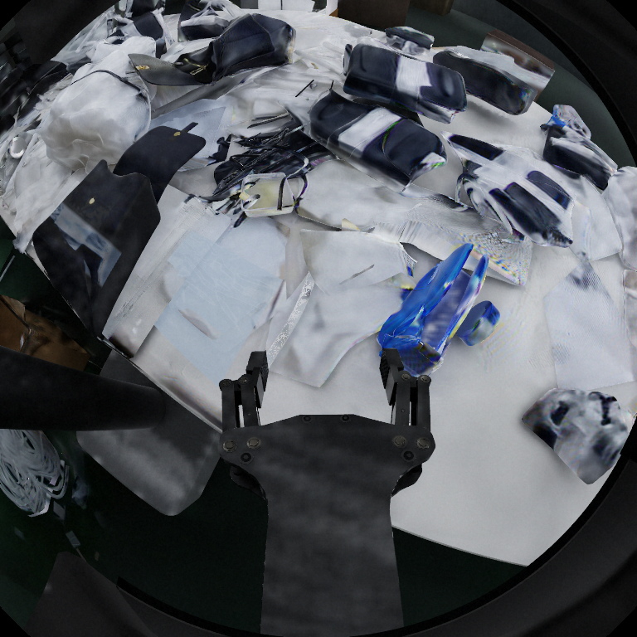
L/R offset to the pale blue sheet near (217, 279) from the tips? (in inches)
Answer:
Left by 6.3 in.
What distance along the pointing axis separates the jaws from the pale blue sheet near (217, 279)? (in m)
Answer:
0.270 m.
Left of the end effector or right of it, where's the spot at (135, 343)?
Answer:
Left.
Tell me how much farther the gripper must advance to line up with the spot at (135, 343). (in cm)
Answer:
18.5 cm.
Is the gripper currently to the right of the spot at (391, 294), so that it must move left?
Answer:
No.
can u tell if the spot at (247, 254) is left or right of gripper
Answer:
Left.
